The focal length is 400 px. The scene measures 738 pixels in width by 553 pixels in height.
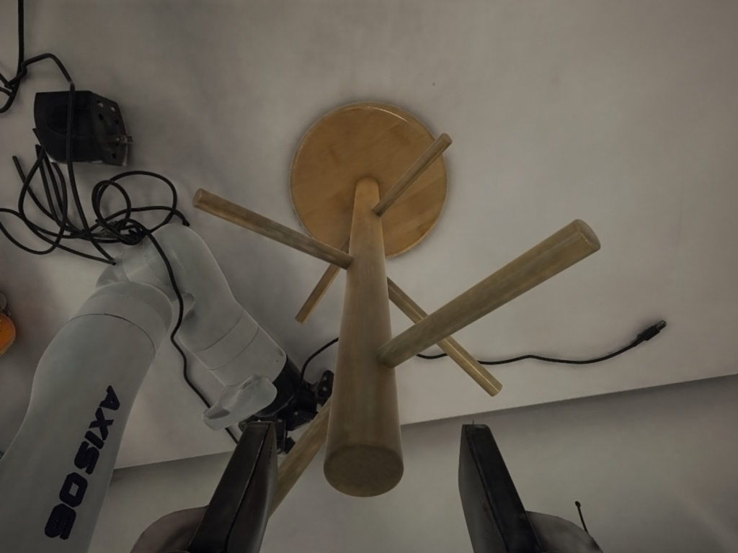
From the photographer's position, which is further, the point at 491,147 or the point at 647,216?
the point at 647,216

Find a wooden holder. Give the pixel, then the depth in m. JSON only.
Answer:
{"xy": [344, 163], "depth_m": 0.400}

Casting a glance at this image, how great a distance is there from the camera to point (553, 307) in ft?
1.610

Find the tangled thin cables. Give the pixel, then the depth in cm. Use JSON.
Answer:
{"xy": [119, 229], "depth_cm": 38.6}

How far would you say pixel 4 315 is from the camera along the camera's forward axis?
48.7 cm

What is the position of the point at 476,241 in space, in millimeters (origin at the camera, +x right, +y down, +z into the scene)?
(122, -40, 453)

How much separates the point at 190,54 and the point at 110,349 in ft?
0.896

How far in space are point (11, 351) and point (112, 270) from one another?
25.7 centimetres

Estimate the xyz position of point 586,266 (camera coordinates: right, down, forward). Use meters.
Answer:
(0.254, -0.012, 0.466)

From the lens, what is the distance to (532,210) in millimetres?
437

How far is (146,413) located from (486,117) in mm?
580

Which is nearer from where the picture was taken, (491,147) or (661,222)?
(491,147)

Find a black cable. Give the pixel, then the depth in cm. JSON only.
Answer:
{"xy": [646, 334], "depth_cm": 49.6}

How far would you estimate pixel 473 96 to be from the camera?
0.388m

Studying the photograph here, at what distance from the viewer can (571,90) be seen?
38.6 cm

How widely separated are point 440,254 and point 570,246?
370 mm

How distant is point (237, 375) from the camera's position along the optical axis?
440mm

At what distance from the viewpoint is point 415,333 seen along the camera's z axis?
0.127m

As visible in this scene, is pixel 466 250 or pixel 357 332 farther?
pixel 466 250

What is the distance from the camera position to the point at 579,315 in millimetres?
495
